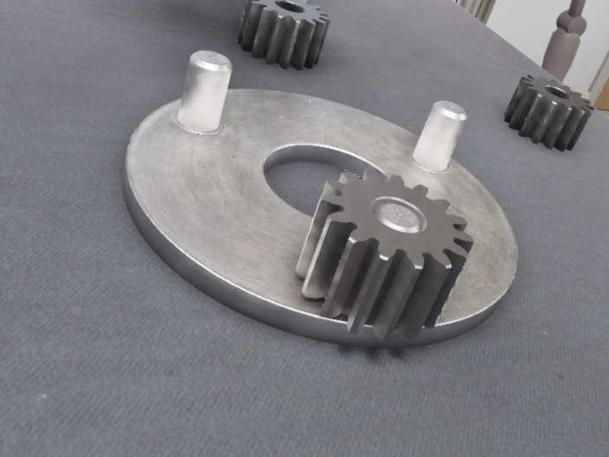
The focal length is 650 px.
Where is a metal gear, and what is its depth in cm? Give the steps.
Location: (265, 34)
Endpoints: (241, 19), (323, 41)
Span in the image = √((323 − 241)² + (41 − 19)²) = 85 px
Real span ≈ 4.2 cm
Depth = focal length × real span / span in the image = 650 × 4.2 / 85 = 32.1 cm
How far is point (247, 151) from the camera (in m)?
0.225
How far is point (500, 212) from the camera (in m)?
0.248
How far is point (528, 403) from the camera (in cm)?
17.7
